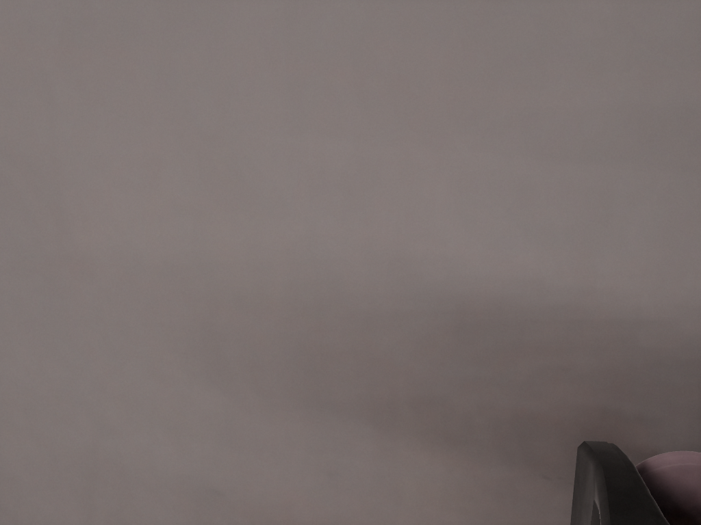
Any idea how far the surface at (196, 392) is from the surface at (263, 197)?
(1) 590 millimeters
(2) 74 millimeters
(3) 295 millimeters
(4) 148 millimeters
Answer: 2
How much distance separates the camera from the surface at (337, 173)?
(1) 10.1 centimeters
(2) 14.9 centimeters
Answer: 2
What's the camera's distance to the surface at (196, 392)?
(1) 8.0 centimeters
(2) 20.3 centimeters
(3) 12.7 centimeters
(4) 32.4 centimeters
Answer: 2
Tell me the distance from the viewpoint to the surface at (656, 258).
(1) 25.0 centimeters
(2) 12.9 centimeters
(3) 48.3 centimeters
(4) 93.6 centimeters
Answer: 2
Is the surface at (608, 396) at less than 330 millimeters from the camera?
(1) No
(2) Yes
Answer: 2
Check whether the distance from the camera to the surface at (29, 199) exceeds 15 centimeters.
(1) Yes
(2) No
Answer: 1
